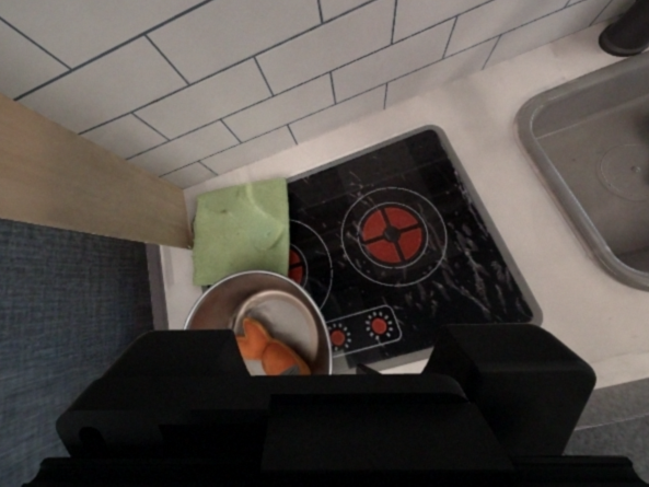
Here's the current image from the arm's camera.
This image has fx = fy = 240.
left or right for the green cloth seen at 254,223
Pretty sure it's left.
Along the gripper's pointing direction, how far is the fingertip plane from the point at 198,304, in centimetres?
About 5.3 cm, forward only.
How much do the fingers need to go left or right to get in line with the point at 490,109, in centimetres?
For the point at 490,109: 16.0 cm to the right.
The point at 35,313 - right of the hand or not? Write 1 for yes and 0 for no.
0
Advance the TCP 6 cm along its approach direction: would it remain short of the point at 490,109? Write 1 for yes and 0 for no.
1
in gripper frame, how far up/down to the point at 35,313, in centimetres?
In the gripper's own frame, the vertical correction needed to align with the point at 35,313 is 2.0 cm down.
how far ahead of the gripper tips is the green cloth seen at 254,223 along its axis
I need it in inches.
4.9 in.
